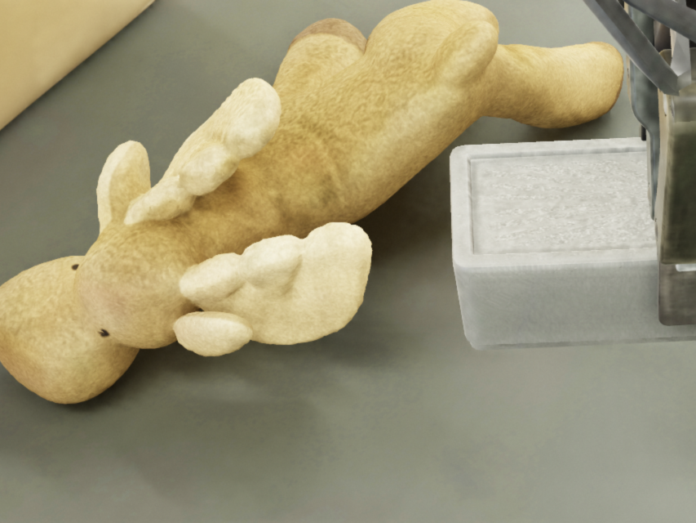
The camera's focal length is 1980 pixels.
Query: Find the depth of the brown plush toy at (x=347, y=152). A rough figure will do.
Result: 63 cm
Query: Quick check: how far is the brown plush toy at (x=347, y=152) from the surface at (x=588, y=0)? A rough figure will do.
Result: 31 cm
Query: What's farther from the viewpoint: the surface at (x=321, y=111) or the surface at (x=594, y=296)?
Result: the surface at (x=321, y=111)
Query: What's the depth of the surface at (x=588, y=0) in this frame? A rough figure will do.
Result: 33 cm
Query: What's the range from the camera to the surface at (x=321, y=288)? A rough figure will do.
Result: 60 cm
Query: How far does the surface at (x=25, y=277) lie from the point of view of this shot? A rough figure will do.
Result: 63 cm
Query: Judging from the image, how far is the surface at (x=25, y=277) from the surface at (x=321, y=111)? A rough figure will do.
Result: 11 cm
